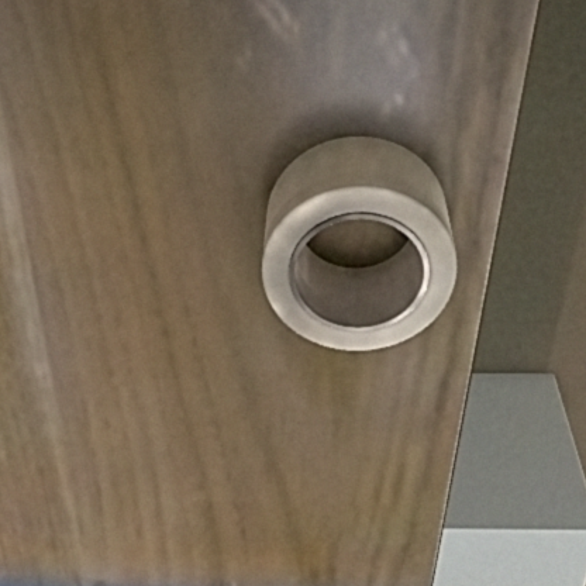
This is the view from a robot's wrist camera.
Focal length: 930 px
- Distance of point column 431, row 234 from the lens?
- It's about 18 cm away.
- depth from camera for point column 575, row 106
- 111 cm.
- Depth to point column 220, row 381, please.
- I'd estimate 24 cm.
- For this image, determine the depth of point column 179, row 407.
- Close to 24 cm.
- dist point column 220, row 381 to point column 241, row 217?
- It's about 5 cm.
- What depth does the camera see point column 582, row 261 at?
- 123 cm.
